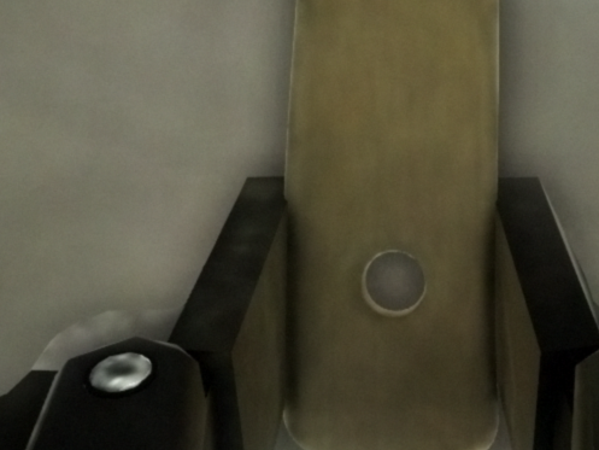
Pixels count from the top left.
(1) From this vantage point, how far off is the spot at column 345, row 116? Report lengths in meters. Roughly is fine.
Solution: 0.10 meters.
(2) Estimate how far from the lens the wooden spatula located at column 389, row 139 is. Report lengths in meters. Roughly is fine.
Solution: 0.10 meters.
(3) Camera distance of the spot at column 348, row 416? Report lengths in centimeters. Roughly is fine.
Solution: 10 centimeters.
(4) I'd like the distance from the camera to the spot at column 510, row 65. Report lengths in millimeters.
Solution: 127 millimeters.
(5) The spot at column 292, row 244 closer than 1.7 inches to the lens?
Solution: No.
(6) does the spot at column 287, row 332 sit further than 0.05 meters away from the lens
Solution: Yes.
